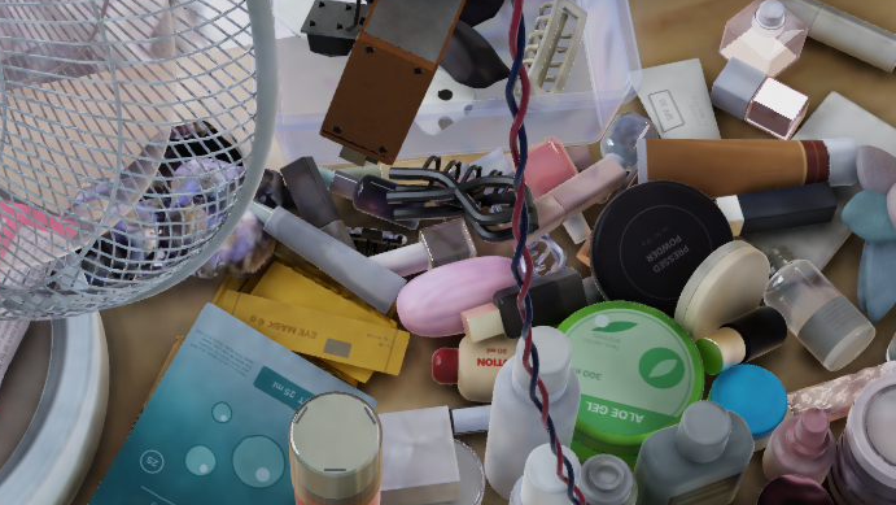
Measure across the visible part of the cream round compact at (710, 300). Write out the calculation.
Real size ≈ 6.9 cm
Edges: (681, 326), (763, 254)
Size in the image = √((763 − 681)² + (326 − 254)²) = 109 px
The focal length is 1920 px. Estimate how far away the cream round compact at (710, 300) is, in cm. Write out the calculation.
Depth = focal length × real size / size in the image = 1920 × 6.9 / 109 = 121.5 cm
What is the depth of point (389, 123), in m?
1.010
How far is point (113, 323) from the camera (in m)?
1.231
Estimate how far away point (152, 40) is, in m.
0.786
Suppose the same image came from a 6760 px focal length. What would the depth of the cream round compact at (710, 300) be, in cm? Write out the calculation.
Depth = focal length × real size / size in the image = 6760 × 6.9 / 109 = 427.9 cm
